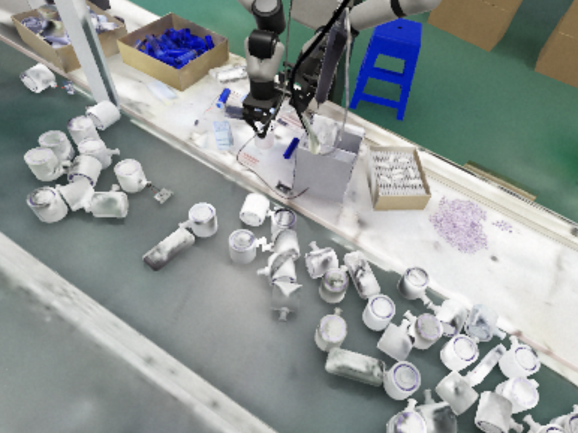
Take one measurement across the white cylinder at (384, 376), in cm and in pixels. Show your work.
Physical size: about 16.5 cm
Opposite edges: (326, 365), (420, 384)
Size in pixels = sqrt((420 - 326)^2 + (384 - 365)^2) = 96 px
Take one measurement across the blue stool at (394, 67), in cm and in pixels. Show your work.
Physical size: about 28.7 cm
Opposite edges: (363, 60), (414, 72)
Size in pixels = sqrt((414 - 363)^2 + (72 - 60)^2) = 52 px
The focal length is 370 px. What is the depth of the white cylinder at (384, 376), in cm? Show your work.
Depth = focal length * physical size / size in pixels = 370 * 16.5 / 96 = 63.6 cm
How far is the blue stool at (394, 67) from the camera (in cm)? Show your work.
Depth = focal length * physical size / size in pixels = 370 * 28.7 / 52 = 204.2 cm
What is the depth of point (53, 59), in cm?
101.0
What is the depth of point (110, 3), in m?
1.222
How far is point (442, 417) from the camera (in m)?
0.617
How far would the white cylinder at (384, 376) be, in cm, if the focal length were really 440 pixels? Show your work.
Depth = focal length * physical size / size in pixels = 440 * 16.5 / 96 = 75.6 cm
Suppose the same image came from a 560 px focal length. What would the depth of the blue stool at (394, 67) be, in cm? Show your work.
Depth = focal length * physical size / size in pixels = 560 * 28.7 / 52 = 309.1 cm
